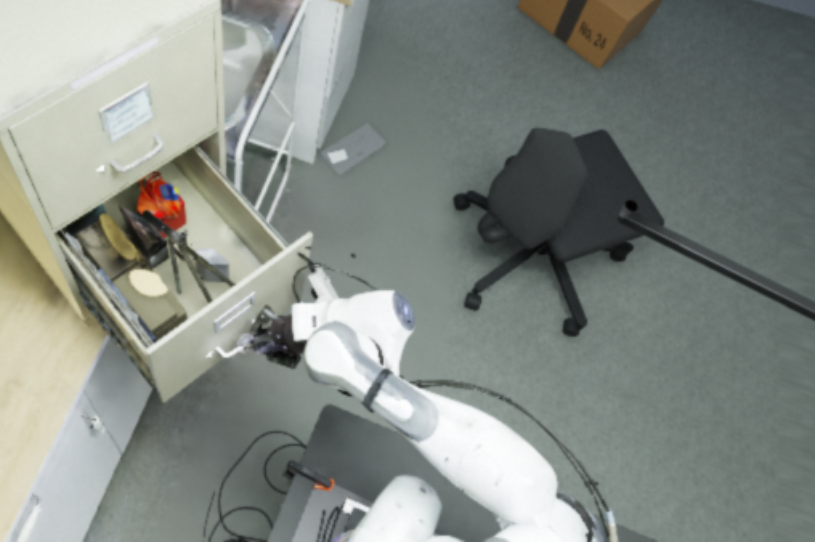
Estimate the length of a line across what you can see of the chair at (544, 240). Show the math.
Physical span ~ 70.5 cm
Edge pixels: (466, 307), (630, 168)
Span in pixels = sqrt((630 - 466)**2 + (307 - 168)**2) = 215 px
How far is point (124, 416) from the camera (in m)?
2.255
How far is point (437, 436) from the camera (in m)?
1.130
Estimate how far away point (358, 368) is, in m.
1.204
